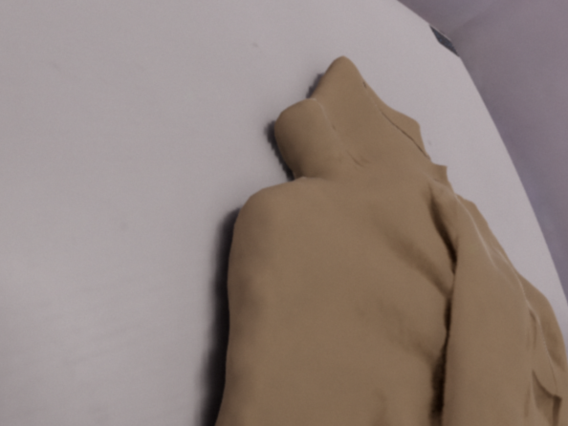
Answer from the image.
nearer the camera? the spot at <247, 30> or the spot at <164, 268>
the spot at <164, 268>
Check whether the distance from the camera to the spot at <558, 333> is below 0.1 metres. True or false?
false
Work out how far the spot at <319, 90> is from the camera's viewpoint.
0.244 metres
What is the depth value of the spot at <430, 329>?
0.190 metres
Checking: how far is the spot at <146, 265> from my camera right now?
0.140 metres
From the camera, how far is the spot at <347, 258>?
0.179 metres
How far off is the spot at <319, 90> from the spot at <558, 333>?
0.227 metres
